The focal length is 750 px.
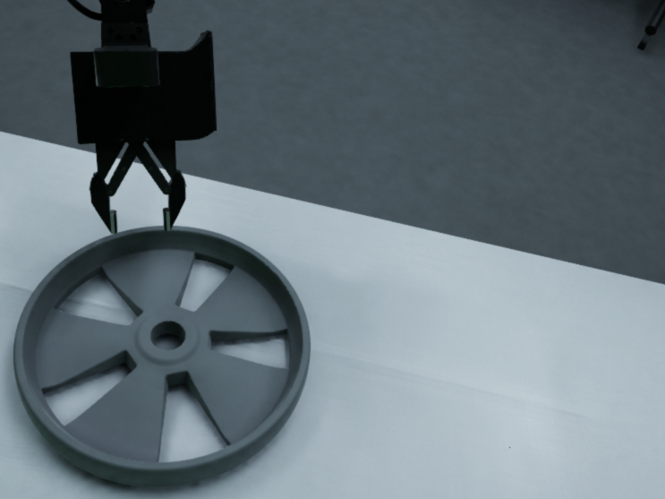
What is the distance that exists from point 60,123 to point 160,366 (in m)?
1.444

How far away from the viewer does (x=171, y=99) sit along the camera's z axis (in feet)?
2.210

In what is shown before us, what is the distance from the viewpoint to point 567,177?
7.126 ft

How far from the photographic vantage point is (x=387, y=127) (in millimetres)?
2190

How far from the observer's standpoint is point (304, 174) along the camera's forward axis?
2.013 metres

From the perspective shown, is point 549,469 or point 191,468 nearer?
point 191,468

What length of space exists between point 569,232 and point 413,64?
767mm

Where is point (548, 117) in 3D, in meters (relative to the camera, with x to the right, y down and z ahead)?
(0.673, -0.411, 2.341)

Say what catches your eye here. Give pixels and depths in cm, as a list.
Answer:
- gray spoked wheel [239,412]: 73.5 cm

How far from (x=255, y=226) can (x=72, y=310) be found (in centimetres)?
23.4

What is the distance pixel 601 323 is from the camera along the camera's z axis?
0.899 metres

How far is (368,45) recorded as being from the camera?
8.002 feet

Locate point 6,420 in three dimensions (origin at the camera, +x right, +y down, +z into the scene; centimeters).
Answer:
(-30.7, 16.1, 71.0)

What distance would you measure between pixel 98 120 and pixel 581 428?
579mm

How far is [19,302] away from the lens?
31.24 inches

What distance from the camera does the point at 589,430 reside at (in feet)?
2.631

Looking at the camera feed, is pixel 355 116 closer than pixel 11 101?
No

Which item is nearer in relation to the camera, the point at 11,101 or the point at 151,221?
the point at 151,221
